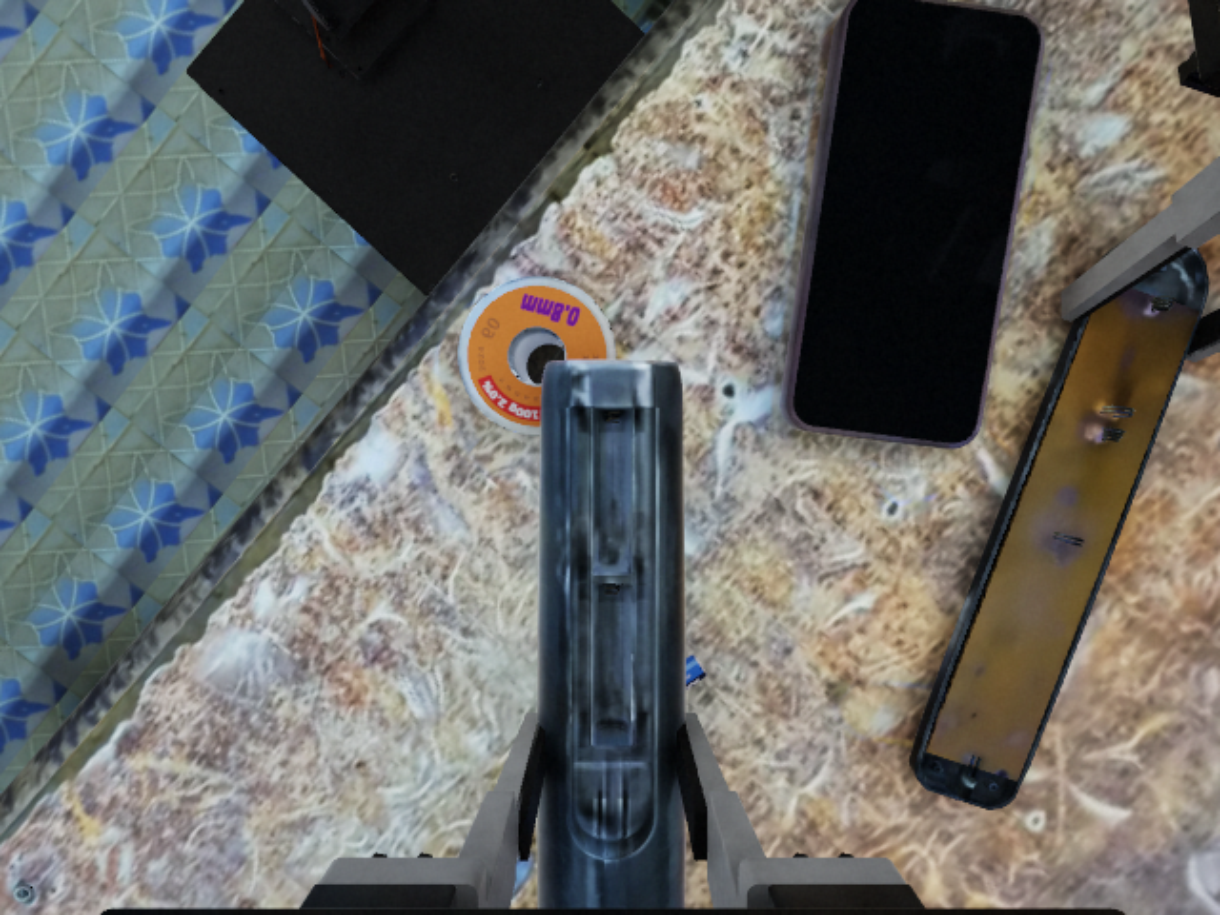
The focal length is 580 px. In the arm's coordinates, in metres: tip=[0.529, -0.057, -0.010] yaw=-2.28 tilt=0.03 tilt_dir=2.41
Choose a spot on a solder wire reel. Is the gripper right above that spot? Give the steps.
Solder wire reel: at (492, 357)
Going straight down, the gripper lands at: (611, 648)
Error right in the picture: about -0.040 m
Error up in the picture: about 0.117 m
Picture right, in the arm's axes = (cos(yaw), sin(yaw)) = (cos(-2.28), sin(-2.28)) = (-0.651, -0.759)
Picture up, in the arm's axes = (-sin(yaw), cos(yaw)) = (0.759, -0.651)
Move = error right * picture right + error up * picture up = -0.040 * (-0.651, -0.759) + 0.117 * (0.759, -0.651) = (0.115, -0.046) m
New position = tip + move = (0.529, -0.057) + (0.115, -0.046) = (0.644, -0.103) m
Length of the move = sqrt(0.115^2 + (-0.046)^2) = 0.124 m
Lined up (within 0.02 m)? 0.124 >= 0.02, so no
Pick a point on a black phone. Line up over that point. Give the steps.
Black phone: at (935, 254)
Going straight down, the gripper lands at: (611, 648)
Error right in the picture: about 0.123 m
Error up in the picture: about 0.159 m
Picture right, in the arm's axes = (cos(yaw), sin(yaw)) = (cos(-2.28), sin(-2.28)) = (-0.651, -0.759)
Picture up, in the arm's axes = (-sin(yaw), cos(yaw)) = (0.759, -0.651)
Move = error right * picture right + error up * picture up = 0.123 * (-0.651, -0.759) + 0.159 * (0.759, -0.651) = (0.041, -0.197) m
New position = tip + move = (0.529, -0.057) + (0.041, -0.197) = (0.570, -0.254) m
Length of the move = sqrt(0.041^2 + (-0.197)^2) = 0.201 m
Lined up already (within 0.02 m)? 0.201 >= 0.02, so no
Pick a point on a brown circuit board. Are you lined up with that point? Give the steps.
Brown circuit board: at (1133, 368)
Going straight down, the gripper lands at: (611, 648)
Error right in the picture: about 0.204 m
Error up in the picture: about 0.117 m
Picture right, in the arm's axes = (cos(yaw), sin(yaw)) = (cos(-2.28), sin(-2.28)) = (-0.651, -0.759)
Picture up, in the arm's axes = (-sin(yaw), cos(yaw)) = (0.759, -0.651)
Move = error right * picture right + error up * picture up = 0.204 * (-0.651, -0.759) + 0.117 * (0.759, -0.651) = (-0.044, -0.231) m
New position = tip + move = (0.529, -0.057) + (-0.044, -0.231) = (0.485, -0.288) m
Length of the move = sqrt((-0.044)^2 + (-0.231)^2) = 0.235 m
Lined up (within 0.02 m)? 0.235 >= 0.02, so no
